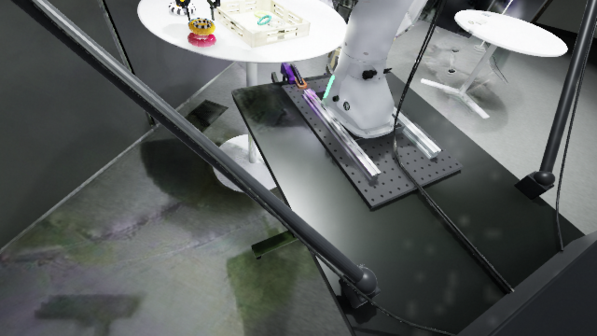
I wonder if the point at (209, 18) is further away from the camera than the yellow ring at (194, 30). Return a boolean.
=> True
By what amount is the point at (331, 14) deeper than the point at (508, 287)?
=> Roughly 807 mm
Report the depth value at the wooden tray at (244, 20).
=> Roughly 1059 mm
